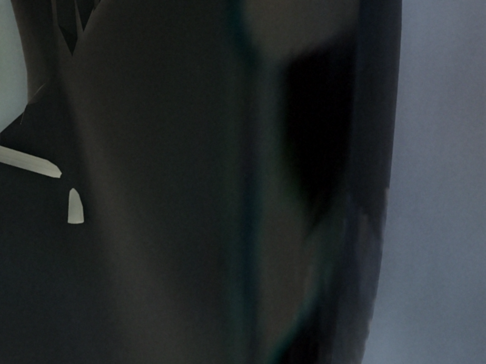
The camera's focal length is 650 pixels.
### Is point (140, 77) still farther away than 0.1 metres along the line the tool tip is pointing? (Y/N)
N

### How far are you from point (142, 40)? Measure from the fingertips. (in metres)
0.070 metres

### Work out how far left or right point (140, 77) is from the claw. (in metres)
left by 0.027 metres

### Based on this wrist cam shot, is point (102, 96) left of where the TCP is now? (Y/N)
Y

